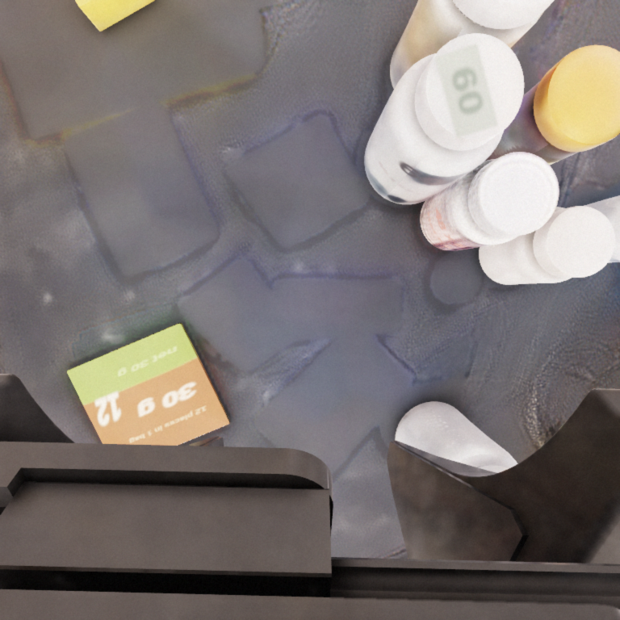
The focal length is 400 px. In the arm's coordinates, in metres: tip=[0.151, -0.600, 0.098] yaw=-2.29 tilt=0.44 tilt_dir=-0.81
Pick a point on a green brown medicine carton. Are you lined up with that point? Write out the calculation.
Green brown medicine carton: pixel (145, 384)
Where the gripper would land: (301, 375)
Offset right in the picture ≈ -0.099 m
Offset up in the picture ≈ -0.005 m
Picture right, in the arm's axes = (cos(yaw), sin(yaw)) = (cos(-2.29), sin(-2.29)) = (-0.659, -0.752)
Picture up, in the arm's axes = (-sin(yaw), cos(yaw)) = (0.752, -0.659)
Move = offset right × picture right + offset up × picture up = -0.099 × (-0.659, -0.752) + (-0.005) × (0.752, -0.659) = (0.061, 0.078) m
New position = tip + move = (0.151, -0.600) + (0.061, 0.078) = (0.212, -0.522) m
Distance to move = √(0.061² + 0.078²) = 0.099 m
Lined up (within 0.02 m)? 0.099 ≥ 0.02, so no
